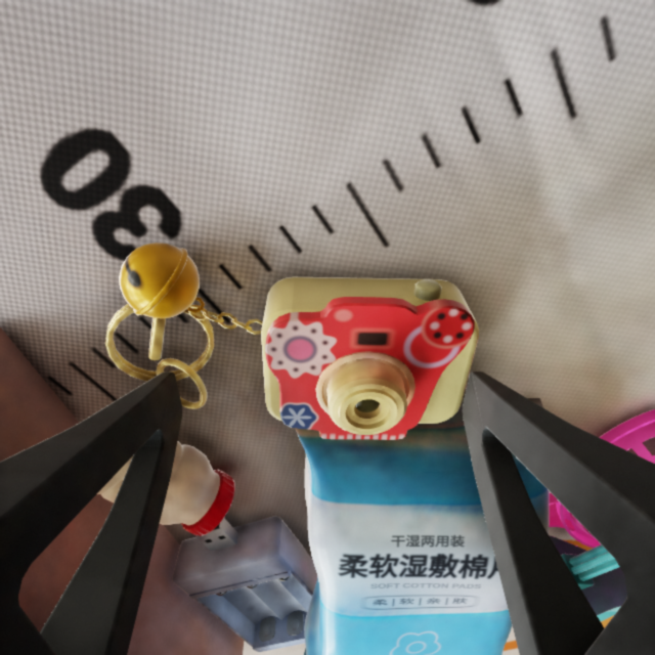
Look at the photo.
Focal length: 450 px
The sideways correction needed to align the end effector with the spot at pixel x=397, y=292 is 2 cm right.
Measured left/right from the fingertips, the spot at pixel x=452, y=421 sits 4 cm right.
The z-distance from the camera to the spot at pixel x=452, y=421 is 14 cm.
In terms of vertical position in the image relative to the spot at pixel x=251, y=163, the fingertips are further down.
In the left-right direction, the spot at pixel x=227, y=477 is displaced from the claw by 3 cm left.
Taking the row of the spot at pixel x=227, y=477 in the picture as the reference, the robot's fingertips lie above it.
